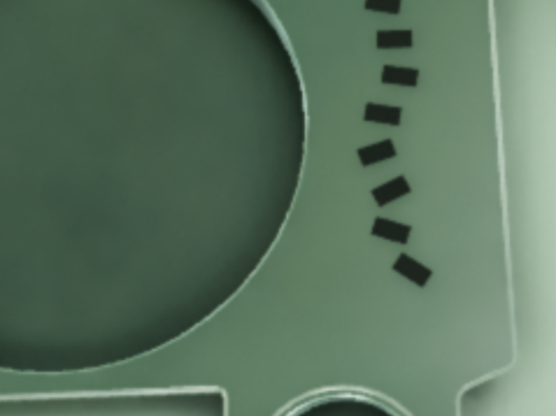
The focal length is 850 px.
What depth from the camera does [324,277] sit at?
0.452ft

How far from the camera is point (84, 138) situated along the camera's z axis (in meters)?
0.16

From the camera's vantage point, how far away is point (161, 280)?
0.487 ft

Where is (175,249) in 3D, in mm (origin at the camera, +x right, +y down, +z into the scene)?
(-17, 7, 150)

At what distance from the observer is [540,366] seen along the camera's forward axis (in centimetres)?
13.9

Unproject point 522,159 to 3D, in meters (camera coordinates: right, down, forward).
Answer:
(0.043, -0.009, 0.149)

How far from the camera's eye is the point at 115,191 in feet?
0.51

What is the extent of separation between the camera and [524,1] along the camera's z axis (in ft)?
0.52

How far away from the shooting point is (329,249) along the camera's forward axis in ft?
0.46

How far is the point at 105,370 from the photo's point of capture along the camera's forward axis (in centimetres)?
13.8

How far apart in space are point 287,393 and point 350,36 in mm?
62

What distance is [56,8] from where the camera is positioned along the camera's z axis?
166 mm

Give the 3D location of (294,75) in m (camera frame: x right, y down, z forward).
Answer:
(0.003, -0.023, 0.156)
